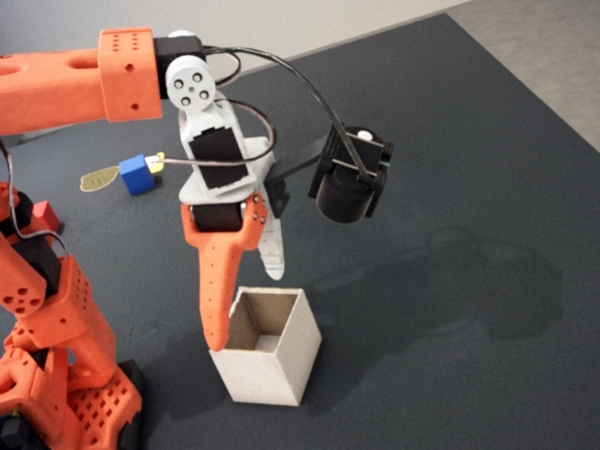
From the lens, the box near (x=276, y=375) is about 426 millimetres away.
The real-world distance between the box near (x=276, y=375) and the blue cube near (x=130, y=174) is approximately 373 millimetres.
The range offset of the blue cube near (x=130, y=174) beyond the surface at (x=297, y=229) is 121 millimetres.
